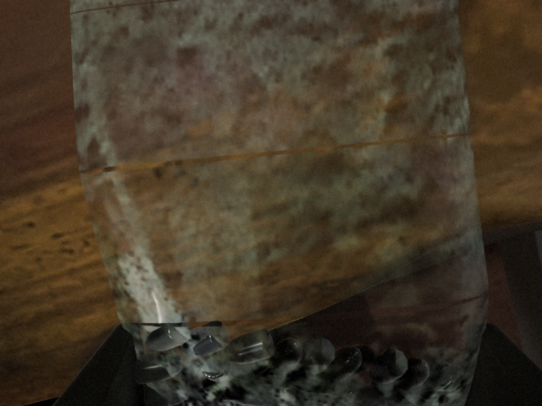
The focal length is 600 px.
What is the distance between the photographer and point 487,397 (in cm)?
9.0

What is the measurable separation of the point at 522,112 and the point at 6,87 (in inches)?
4.53

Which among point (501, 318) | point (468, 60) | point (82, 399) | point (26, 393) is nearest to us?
point (82, 399)

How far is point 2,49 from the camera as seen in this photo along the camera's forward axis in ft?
0.417

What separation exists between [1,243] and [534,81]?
135 mm

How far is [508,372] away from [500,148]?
0.239ft

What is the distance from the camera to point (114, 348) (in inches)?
3.48

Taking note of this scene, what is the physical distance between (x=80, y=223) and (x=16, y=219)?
0.052ft

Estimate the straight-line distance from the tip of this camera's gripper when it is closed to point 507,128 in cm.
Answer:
7.5

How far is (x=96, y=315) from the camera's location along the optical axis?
17.1cm

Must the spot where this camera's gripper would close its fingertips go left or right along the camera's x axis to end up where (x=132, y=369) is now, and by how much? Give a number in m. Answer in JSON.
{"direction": "left", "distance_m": 0.027}

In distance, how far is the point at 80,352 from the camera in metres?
0.179

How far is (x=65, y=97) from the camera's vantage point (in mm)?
133

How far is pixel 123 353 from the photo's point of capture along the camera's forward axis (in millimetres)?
87

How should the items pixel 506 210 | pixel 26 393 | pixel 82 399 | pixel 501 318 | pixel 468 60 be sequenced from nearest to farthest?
pixel 82 399
pixel 468 60
pixel 506 210
pixel 26 393
pixel 501 318

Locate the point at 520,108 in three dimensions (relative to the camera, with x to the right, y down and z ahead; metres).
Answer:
(0.056, -0.021, 0.136)

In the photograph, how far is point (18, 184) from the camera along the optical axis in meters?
0.146

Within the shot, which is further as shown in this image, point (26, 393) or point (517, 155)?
point (26, 393)

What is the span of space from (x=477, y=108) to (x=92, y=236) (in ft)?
0.324

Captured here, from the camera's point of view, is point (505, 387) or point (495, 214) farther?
point (495, 214)

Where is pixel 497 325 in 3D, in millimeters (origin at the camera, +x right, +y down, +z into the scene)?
(456, 246, 1214)

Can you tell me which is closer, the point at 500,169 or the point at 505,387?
the point at 505,387

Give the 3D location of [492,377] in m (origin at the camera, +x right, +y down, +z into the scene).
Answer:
(0.032, 0.026, 0.088)

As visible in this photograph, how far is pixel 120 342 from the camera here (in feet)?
0.295

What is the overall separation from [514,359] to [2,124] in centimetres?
11.5

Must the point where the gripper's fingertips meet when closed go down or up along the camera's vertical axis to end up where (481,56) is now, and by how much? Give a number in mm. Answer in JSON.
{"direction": "up", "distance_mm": 55}

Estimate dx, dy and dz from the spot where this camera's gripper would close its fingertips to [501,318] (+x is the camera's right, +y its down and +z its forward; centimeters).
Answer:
(45.5, 20.7, 110.3)
